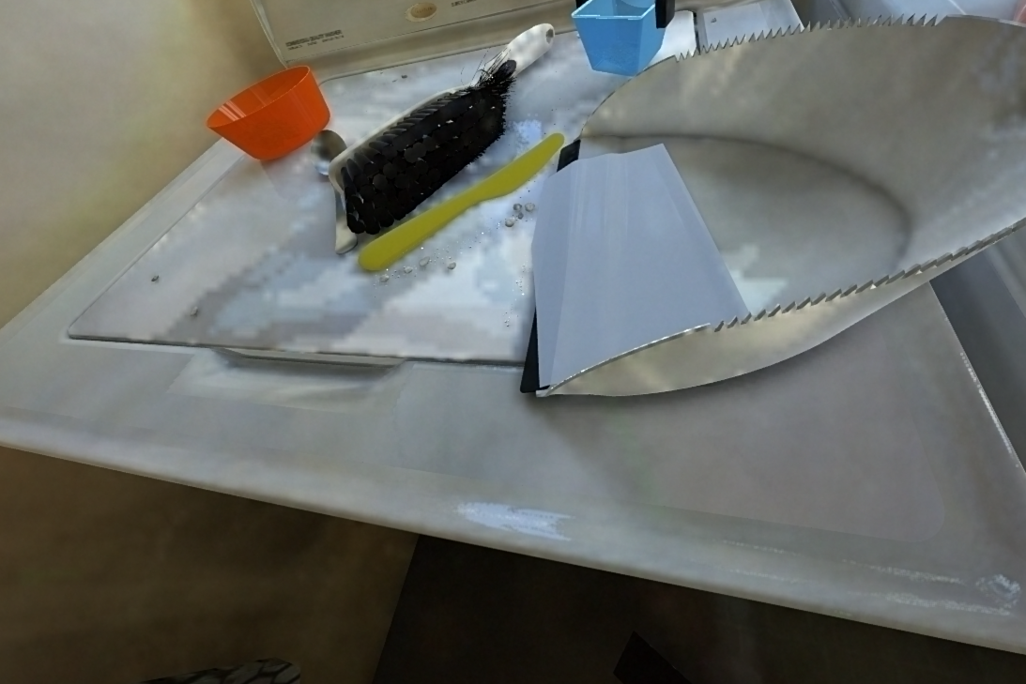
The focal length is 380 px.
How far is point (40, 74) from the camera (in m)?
0.397
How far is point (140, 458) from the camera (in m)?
0.212
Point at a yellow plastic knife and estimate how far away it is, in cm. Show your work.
Pixel: (374, 253)
Opposite edges: (360, 265), (562, 145)
Size in the image = √((562 - 360)² + (265 - 145)²) = 235 px
Physical size ≈ 17.0 cm
Distance = focal length · physical size / size in the image = 380 · 17.0 / 235 = 27.5 cm
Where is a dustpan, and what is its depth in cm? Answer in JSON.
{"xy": [1005, 133], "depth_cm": 14.8}
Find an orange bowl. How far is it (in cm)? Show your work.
Pixel: (269, 104)
Opposite edges: (227, 140), (320, 93)
Size in the image = √((320 - 227)² + (140 - 93)²) = 104 px
Physical size ≈ 10.4 cm
Distance = focal length · physical size / size in the image = 380 · 10.4 / 104 = 38.0 cm
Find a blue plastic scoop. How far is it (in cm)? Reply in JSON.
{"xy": [609, 41], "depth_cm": 30.4}
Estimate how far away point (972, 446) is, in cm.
13.4
